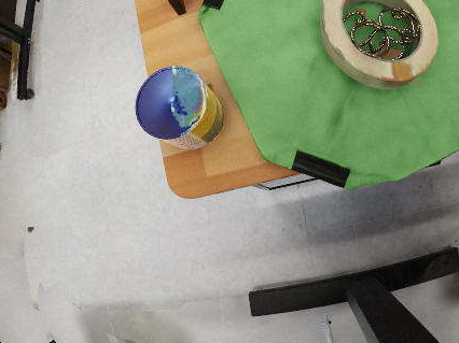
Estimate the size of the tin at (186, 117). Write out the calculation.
Physical size ≈ 8.2 cm
Edge pixels: (147, 78), (211, 142)
Size in the image = √((211 - 147)² + (142 - 78)²) = 91 px
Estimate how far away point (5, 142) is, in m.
1.208
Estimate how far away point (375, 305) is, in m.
0.496
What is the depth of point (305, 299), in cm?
73.4
